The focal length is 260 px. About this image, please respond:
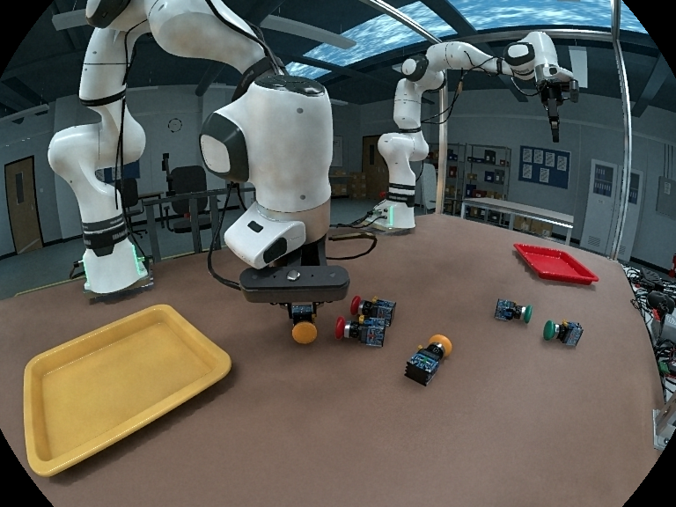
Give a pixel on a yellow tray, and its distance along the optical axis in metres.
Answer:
(109, 395), 0.227 metres

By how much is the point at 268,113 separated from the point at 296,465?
0.34m

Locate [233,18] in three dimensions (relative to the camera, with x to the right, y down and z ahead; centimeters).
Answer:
(-14.6, -32.8, 24.2)

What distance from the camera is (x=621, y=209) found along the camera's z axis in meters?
0.71

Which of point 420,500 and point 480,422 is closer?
point 420,500

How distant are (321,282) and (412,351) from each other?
0.21 metres

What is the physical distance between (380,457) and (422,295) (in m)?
0.40

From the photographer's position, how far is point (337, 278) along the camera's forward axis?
0.910 ft

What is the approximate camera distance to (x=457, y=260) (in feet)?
2.59

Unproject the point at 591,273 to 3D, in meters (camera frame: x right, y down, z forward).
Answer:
(0.834, 0.065, 0.577)

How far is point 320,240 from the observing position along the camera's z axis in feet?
1.05

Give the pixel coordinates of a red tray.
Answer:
(553, 260)

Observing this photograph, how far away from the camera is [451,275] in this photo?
2.191ft

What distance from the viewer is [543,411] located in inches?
8.92

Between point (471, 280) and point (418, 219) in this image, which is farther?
point (418, 219)

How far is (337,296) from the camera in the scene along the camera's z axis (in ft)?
0.94

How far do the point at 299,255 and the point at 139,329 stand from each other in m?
0.36

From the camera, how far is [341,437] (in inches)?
9.42

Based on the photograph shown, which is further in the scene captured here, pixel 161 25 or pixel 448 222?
pixel 448 222
